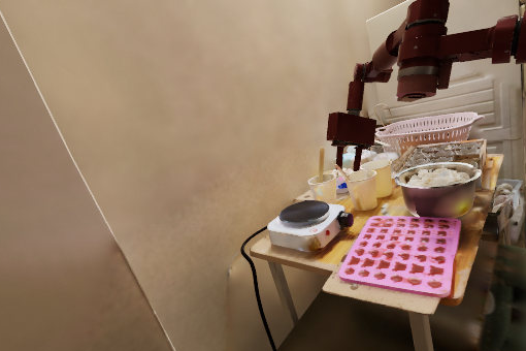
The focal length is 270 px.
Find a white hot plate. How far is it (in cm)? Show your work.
Pixel: (303, 225)
Opposite edges: (268, 226), (352, 226)
Apparent span = 352 − 268 = 84 px
Actual span ≈ 19.5 cm
Depth = focal length × actual span ÷ apparent span = 270 × 19.5 ÷ 84 = 62.7 cm
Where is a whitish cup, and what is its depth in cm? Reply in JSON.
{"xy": [363, 185], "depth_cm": 67.4}
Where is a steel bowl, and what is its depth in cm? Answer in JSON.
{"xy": [458, 204], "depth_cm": 53.2}
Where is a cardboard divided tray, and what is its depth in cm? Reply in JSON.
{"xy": [471, 157], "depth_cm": 72.6}
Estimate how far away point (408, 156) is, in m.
0.84
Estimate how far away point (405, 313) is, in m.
0.70
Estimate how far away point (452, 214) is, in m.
0.54
